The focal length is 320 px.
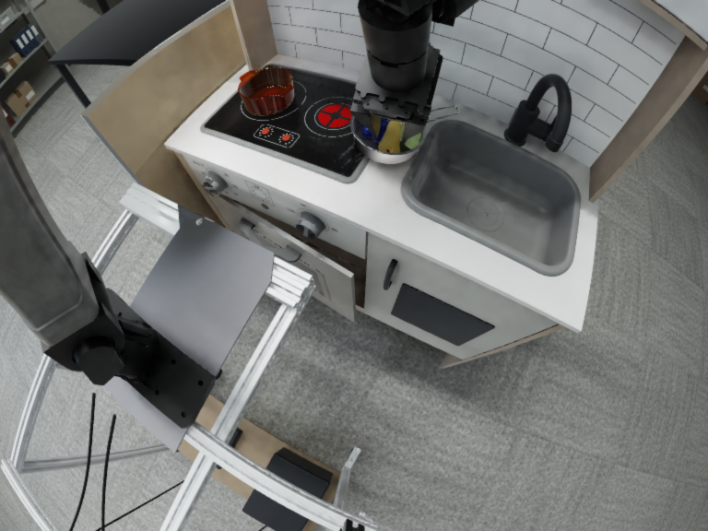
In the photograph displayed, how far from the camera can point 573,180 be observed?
39.5cm

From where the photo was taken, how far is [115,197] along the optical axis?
123.6 centimetres

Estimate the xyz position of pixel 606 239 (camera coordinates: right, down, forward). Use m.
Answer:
(1.110, -0.116, 1.109)

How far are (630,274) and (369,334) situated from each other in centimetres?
117.8

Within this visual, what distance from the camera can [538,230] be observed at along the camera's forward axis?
0.434m

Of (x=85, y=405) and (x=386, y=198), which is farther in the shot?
(x=85, y=405)

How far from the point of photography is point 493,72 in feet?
1.214

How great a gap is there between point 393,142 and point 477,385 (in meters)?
0.834

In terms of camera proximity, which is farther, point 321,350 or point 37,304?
point 321,350

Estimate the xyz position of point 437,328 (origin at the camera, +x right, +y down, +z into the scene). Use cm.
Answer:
(15.9, 12.0, 59.2)

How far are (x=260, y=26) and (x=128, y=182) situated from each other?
4.110 ft

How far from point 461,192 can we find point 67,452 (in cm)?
165.1

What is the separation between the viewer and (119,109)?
0.330m

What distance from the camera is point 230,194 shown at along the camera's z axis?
1.681 feet

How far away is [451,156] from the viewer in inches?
18.71

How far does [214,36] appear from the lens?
40.9cm

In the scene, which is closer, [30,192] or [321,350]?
[30,192]
